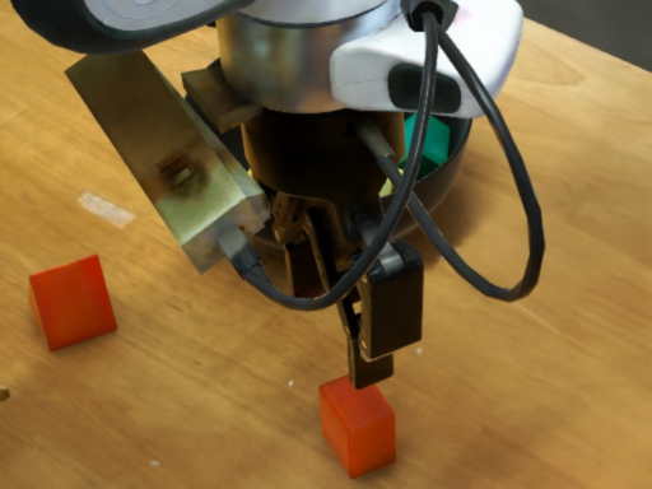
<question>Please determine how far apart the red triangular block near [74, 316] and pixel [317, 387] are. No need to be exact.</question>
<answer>around 14cm</answer>
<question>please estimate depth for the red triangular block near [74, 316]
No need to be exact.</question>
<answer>around 109cm</answer>
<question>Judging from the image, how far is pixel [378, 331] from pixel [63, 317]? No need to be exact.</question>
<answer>around 26cm</answer>
